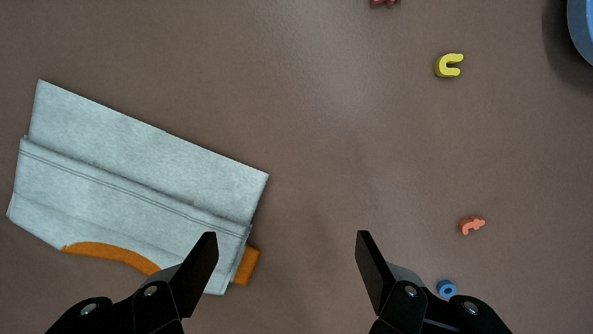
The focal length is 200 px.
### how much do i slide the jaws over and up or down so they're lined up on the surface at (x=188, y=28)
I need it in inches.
4.4 to the left and 6.2 up

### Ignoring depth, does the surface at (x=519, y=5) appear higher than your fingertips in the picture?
yes

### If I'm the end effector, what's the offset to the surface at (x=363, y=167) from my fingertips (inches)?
3.6 to the right, 0.1 up and 5.1 forward

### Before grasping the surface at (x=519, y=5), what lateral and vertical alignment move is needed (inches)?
9.6 to the right and 7.1 up

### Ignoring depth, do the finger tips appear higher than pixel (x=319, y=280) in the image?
yes

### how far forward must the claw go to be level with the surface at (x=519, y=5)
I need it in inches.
5.5

